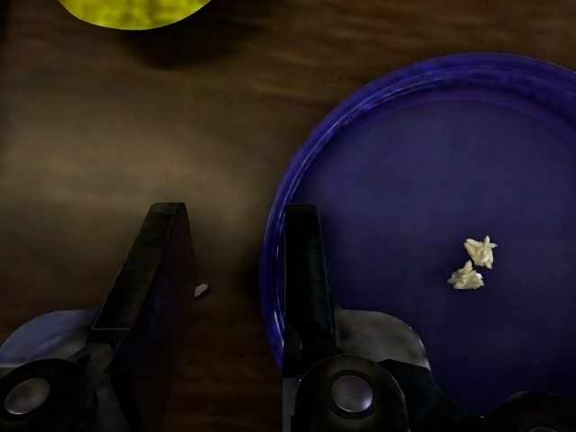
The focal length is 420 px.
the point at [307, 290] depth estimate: 0.061m.
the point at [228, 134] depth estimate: 0.105m.
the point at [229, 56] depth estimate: 0.106m.
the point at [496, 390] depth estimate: 0.101m.
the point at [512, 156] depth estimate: 0.103m.
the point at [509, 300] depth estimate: 0.102m.
